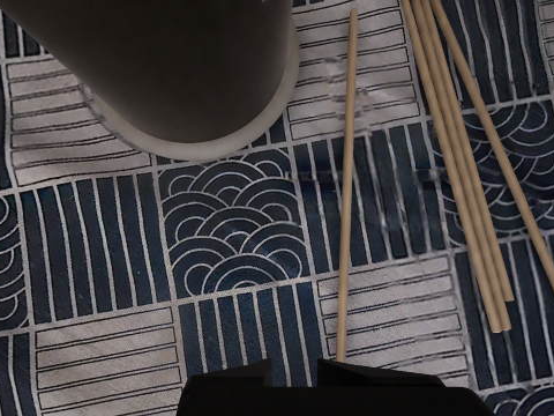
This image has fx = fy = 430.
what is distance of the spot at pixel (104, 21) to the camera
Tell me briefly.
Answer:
Depth: 107 mm.
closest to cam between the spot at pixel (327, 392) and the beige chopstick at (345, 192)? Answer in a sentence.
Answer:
The spot at pixel (327, 392) is in front.
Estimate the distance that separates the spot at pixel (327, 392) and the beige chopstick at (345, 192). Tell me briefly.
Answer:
~150 mm
